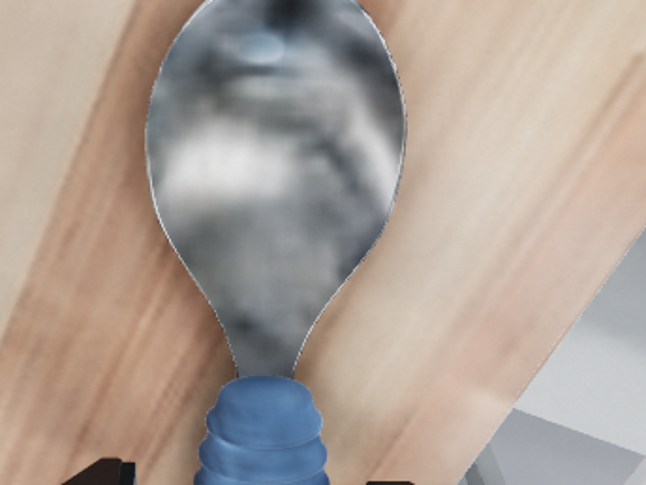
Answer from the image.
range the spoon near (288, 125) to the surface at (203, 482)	5.2 cm.
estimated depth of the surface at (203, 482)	11.2 cm.
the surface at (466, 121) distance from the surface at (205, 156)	3.5 cm.
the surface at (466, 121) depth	10.3 cm.
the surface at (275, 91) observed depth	9.4 cm.
